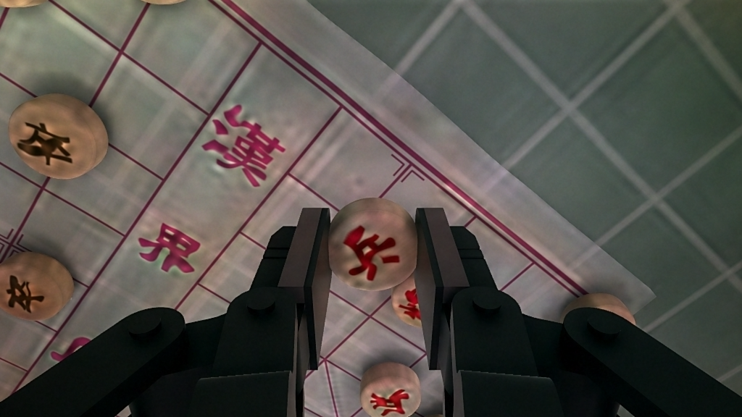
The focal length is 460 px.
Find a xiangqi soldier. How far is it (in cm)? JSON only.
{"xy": [364, 262], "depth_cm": 12.1}
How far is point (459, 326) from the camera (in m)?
0.077
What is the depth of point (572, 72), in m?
0.140
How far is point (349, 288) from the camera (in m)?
0.175
